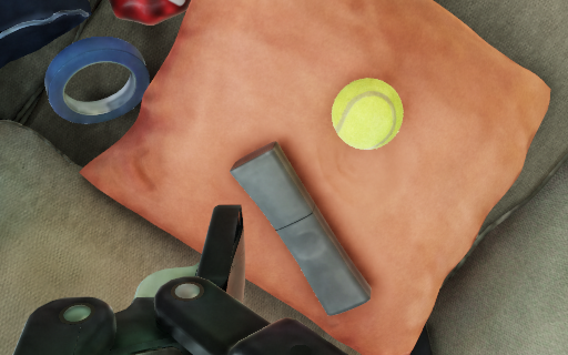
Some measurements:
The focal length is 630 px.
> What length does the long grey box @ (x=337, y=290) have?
19.2 centimetres.
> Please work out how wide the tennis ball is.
6.3 centimetres.
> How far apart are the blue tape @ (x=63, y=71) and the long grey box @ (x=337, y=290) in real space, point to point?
35.5 centimetres.
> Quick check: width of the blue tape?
10.6 centimetres.
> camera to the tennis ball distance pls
53.8 centimetres.
